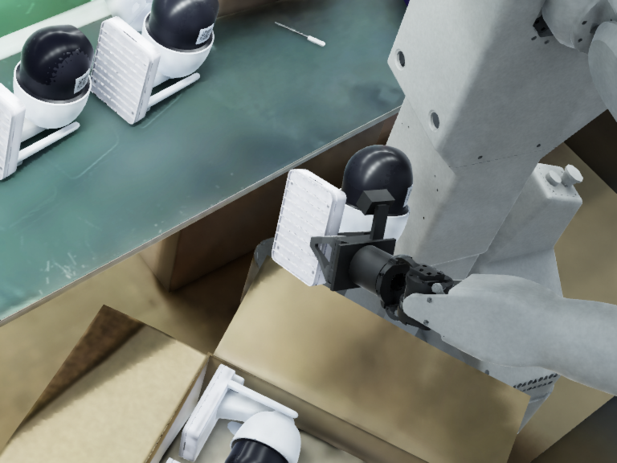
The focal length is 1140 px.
Input: What's the camera's distance to pixel (x=514, y=456)? Round it.
Output: Approximately 2.5 meters.
Input: Which is the closer of the two, pixel (x=403, y=202) or pixel (x=555, y=340)?
Output: Pixel (x=555, y=340) is the nearer one.
Input: Determine whether pixel (x=398, y=211) is positioned at a distance of less than 3 meters from the camera. Write 1 for yes and 0 for no.
Output: 1
Input: How far does the camera sit from pixel (x=330, y=307)? Round it.
Output: Pixel (x=330, y=307) sits about 2.0 meters away.
Input: How much distance separates the camera from pixel (x=87, y=153)? Round it.
Output: 1.8 meters, roughly.
Input: Need depth of pixel (x=451, y=69) from the camera. Round it.
Output: Approximately 1.5 meters.
